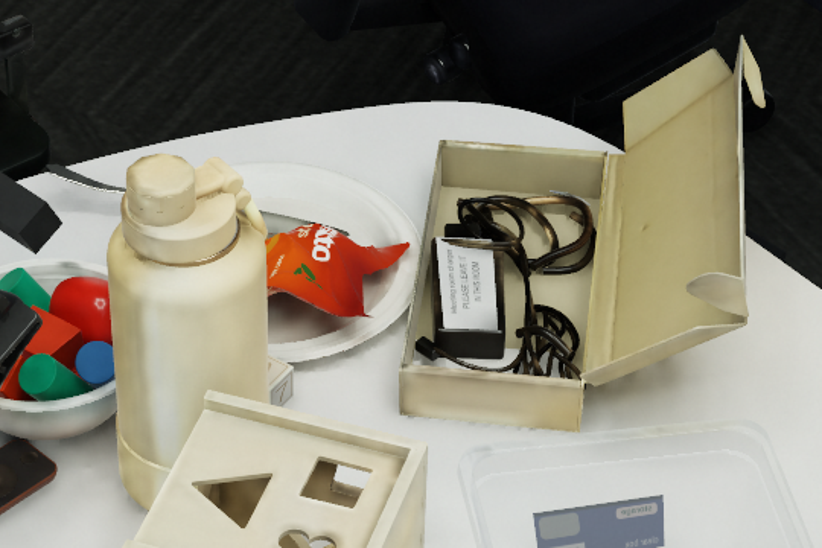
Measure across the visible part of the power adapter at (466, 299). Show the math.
Real size ≈ 5.1 cm
Edge pixels: (431, 299), (504, 299)
Size in pixels = 504 − 431 = 73 px
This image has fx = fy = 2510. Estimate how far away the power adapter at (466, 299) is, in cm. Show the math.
Distance = focal length × real size / size in pixels = 2510 × 5.1 / 73 = 175.4 cm
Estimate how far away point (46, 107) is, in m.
3.259
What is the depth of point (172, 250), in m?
1.488
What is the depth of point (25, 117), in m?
1.953
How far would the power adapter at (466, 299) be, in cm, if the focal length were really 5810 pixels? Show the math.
Distance = focal length × real size / size in pixels = 5810 × 5.1 / 73 = 405.9 cm
